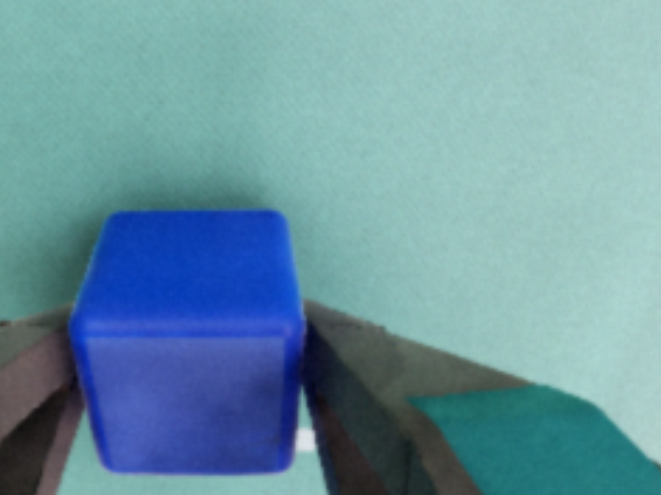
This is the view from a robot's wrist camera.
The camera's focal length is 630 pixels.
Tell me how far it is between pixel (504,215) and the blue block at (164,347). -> ~8.5 centimetres
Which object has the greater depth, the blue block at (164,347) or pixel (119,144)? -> pixel (119,144)
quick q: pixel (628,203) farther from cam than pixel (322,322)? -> yes
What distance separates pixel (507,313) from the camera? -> ~15.8 centimetres
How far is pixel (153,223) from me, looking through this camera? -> ~12.1 centimetres
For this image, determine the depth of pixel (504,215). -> ~14.4 centimetres
